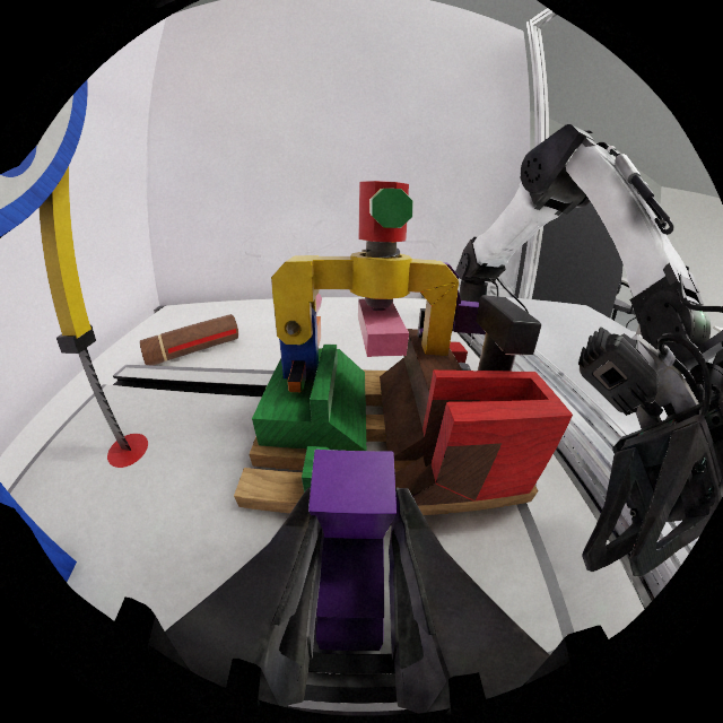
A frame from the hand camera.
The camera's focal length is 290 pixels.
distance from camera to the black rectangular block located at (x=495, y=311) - 13.4 centimeters.
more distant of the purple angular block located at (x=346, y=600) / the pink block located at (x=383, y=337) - The pink block.
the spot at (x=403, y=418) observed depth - 16.4 centimeters.
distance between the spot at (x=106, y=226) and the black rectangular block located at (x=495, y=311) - 73.4 centimeters.
